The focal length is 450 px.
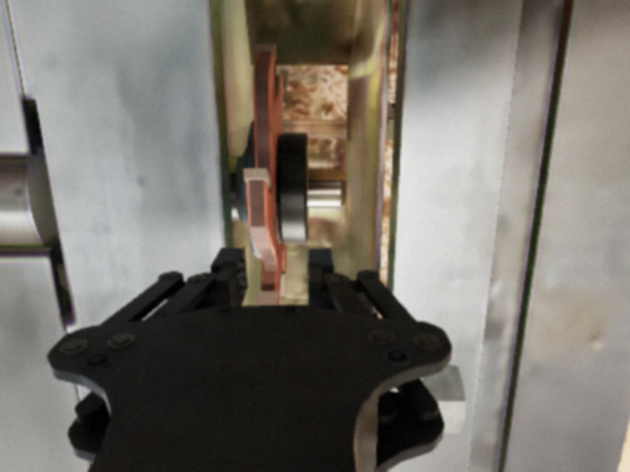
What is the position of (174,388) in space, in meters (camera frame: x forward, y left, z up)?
(0.089, 0.027, -0.030)

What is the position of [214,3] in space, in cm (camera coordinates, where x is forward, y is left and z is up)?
(21.3, 4.7, 10.9)

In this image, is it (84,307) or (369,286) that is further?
(84,307)

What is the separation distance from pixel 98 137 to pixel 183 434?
185 millimetres

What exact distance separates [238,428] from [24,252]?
0.702 feet

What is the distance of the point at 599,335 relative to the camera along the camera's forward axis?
0.25m

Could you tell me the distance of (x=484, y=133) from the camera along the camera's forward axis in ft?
0.72

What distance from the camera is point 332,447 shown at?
74 millimetres

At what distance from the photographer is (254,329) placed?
0.354 feet

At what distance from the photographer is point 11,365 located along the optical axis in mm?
259

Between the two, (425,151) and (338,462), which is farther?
(425,151)

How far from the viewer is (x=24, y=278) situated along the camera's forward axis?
0.797 ft

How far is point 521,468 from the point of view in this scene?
11.01 inches

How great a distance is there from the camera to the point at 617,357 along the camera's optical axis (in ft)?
0.84

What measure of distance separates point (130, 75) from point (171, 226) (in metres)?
0.07

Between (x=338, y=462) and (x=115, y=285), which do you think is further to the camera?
(x=115, y=285)

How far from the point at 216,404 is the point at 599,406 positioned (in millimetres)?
269
